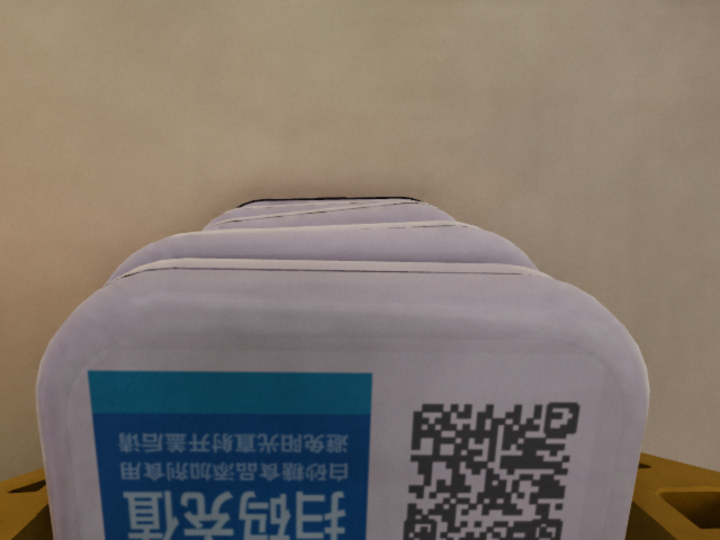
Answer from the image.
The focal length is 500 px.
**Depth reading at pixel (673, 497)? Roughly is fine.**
That's 3 inches.

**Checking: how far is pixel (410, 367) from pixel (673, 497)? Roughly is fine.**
2 inches

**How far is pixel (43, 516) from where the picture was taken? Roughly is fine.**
Maybe 3 inches.

